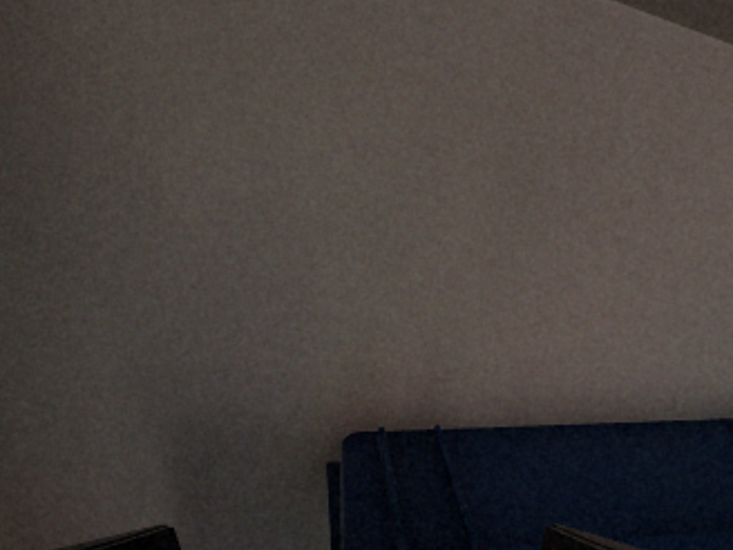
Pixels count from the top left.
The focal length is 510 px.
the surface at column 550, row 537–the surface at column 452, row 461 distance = 136 mm.
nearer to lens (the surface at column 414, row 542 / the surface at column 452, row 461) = The surface at column 414, row 542.
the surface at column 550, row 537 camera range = 91 mm.
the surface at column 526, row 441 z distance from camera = 237 mm.
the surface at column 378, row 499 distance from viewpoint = 200 mm.
